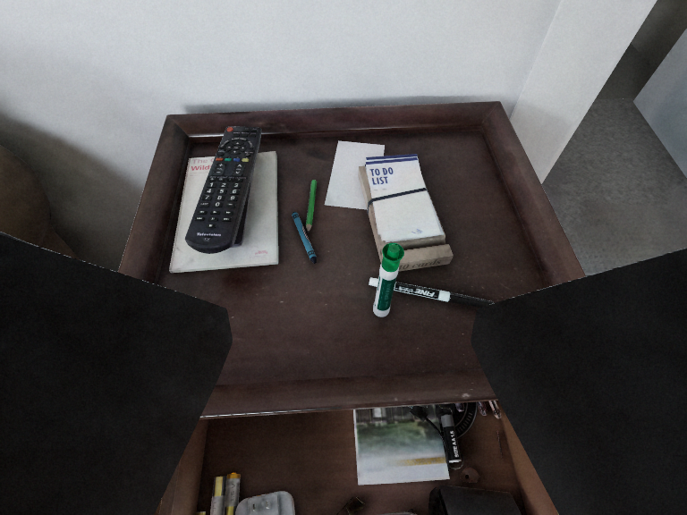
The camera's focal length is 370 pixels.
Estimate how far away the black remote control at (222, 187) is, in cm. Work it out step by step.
Real span ≈ 5.0 cm
Edges: (205, 182), (246, 195)
Apparent span = sqrt((246 - 205)^2 + (195 - 182)^2) = 43 px
Depth = focal length * real span / apparent span = 370 * 5.0 / 43 = 43.0 cm
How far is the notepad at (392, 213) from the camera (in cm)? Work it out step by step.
Real span ≈ 8.1 cm
Edges: (370, 220), (432, 203)
Apparent span = sqrt((432 - 370)^2 + (220 - 203)^2) = 64 px
Depth = focal length * real span / apparent span = 370 * 8.1 / 64 = 46.8 cm
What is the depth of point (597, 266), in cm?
120.3
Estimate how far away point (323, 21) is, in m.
0.49
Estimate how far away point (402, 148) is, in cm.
54.8
